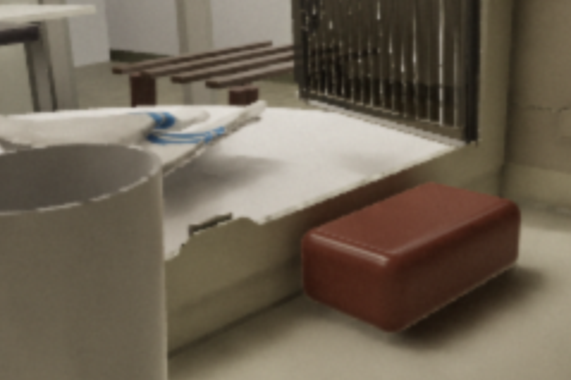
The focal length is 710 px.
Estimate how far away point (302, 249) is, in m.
0.317
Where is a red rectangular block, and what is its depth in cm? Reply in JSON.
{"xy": [428, 264], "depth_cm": 29.1}
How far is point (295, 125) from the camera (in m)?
0.683
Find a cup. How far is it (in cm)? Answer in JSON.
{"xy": [15, 261], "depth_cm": 17.2}
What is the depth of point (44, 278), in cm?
17.4
